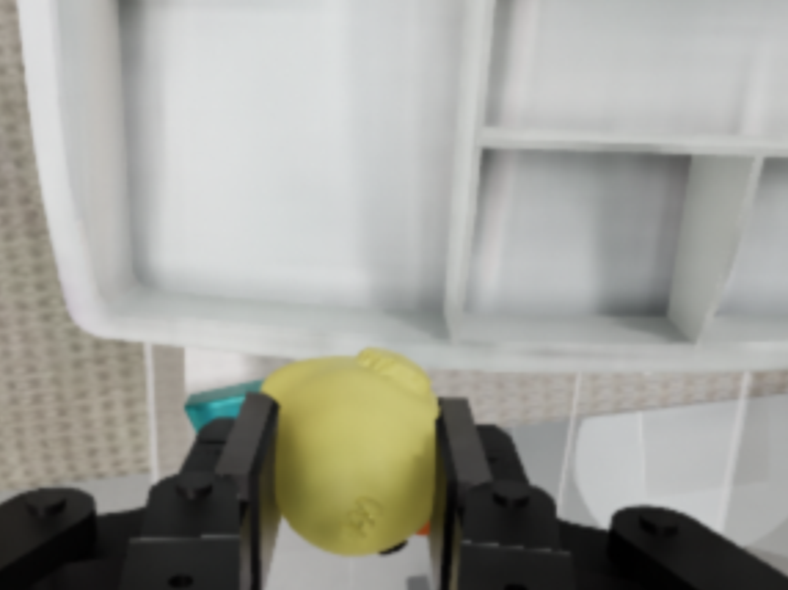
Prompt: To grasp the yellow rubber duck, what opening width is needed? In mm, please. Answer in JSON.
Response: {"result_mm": 26}

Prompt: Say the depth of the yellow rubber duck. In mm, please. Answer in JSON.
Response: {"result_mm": 138}

